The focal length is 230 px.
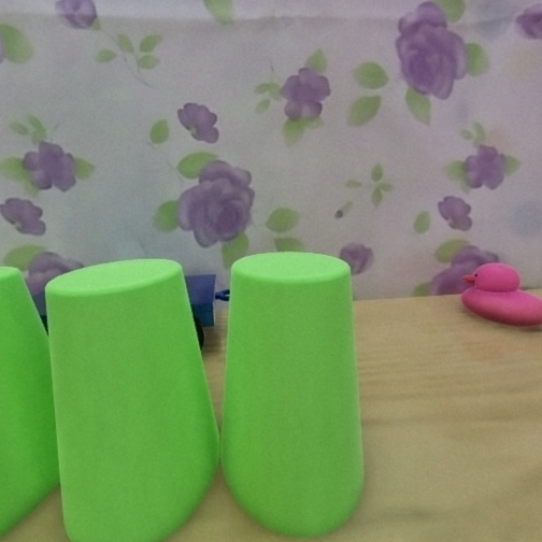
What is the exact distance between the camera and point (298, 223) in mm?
246

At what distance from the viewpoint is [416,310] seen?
9.83 inches

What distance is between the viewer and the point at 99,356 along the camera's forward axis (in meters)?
0.06

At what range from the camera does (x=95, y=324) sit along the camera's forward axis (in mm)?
59

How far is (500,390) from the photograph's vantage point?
151 mm

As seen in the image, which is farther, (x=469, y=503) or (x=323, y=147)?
(x=323, y=147)

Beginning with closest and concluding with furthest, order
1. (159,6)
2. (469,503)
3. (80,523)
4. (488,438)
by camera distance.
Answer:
(80,523) → (469,503) → (488,438) → (159,6)

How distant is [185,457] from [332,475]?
49mm

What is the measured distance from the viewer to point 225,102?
21.2cm

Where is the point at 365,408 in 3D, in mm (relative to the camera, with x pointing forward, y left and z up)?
(133, -47, -71)

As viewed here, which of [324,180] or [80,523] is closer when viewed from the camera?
[80,523]

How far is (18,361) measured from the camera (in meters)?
0.07

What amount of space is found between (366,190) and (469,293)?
13.4 cm

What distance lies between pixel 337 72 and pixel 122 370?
11.55 inches

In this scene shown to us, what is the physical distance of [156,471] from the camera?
0.240ft

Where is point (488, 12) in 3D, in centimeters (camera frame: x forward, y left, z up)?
(24.3, -21.4, 26.3)

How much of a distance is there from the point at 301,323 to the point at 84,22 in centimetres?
31.7
